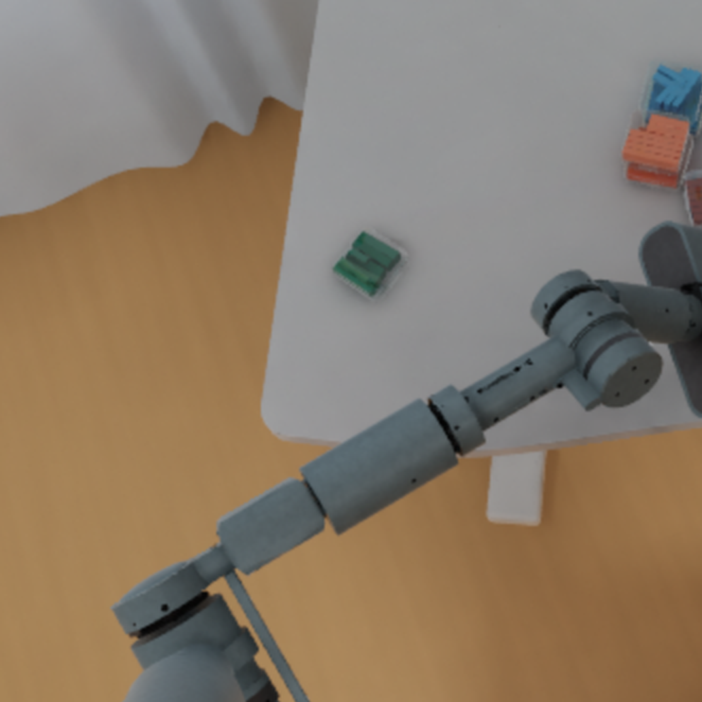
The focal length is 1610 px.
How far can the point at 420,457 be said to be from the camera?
108.1cm

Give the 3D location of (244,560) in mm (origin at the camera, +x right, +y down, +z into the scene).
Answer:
(-70, 138, 1067)

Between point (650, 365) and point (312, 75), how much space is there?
24.12 inches

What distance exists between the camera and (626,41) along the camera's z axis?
1.528 m

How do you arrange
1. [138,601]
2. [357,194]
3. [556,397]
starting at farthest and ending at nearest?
[357,194], [556,397], [138,601]

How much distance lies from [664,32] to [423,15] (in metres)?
0.236

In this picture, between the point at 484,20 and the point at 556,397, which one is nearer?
the point at 556,397

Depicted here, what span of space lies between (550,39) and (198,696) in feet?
2.894

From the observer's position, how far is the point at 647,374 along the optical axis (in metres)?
1.098

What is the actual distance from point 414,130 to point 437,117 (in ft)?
0.084

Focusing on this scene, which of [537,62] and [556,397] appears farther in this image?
[537,62]

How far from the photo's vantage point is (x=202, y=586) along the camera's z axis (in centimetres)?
107.0

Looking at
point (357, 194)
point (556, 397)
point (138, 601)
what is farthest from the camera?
point (357, 194)

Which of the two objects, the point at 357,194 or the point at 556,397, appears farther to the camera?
the point at 357,194

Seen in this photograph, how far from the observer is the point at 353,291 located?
4.898 ft

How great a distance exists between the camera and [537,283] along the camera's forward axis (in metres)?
1.462

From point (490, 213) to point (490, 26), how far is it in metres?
0.200

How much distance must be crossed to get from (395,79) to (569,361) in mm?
542

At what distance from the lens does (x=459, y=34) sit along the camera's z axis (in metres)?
1.564

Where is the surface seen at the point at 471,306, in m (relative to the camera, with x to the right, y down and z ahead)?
(0.110, -0.041, 1.466)

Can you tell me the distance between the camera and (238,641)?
1.065m

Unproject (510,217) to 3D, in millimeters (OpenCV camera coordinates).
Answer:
(147, -124, 1489)

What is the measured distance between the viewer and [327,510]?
1073mm
